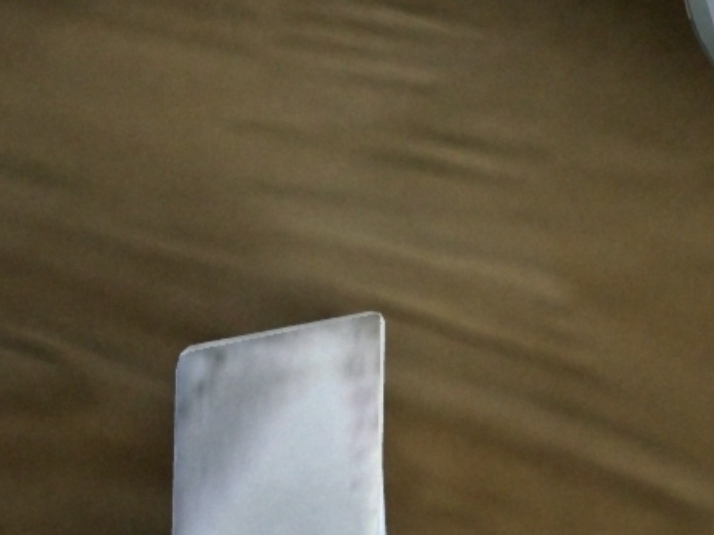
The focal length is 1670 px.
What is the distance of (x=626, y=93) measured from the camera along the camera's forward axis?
13.44 inches

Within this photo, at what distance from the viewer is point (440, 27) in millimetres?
339

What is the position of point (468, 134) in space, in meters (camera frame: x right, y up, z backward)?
(0.022, 0.027, -0.339)

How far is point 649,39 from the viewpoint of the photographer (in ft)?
1.122

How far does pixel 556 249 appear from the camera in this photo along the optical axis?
13.34 inches

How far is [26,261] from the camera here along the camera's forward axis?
332mm

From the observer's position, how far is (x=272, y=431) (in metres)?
0.274

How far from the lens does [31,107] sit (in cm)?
33.3

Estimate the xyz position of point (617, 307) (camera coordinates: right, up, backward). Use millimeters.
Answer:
(52, -8, -339)

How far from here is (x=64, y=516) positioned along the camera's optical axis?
1.082 feet

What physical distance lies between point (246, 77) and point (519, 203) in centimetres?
6.1

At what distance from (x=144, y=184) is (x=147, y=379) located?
0.128 feet

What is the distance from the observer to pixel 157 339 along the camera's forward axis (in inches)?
13.10

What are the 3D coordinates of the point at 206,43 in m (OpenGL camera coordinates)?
(-0.030, 0.045, -0.336)
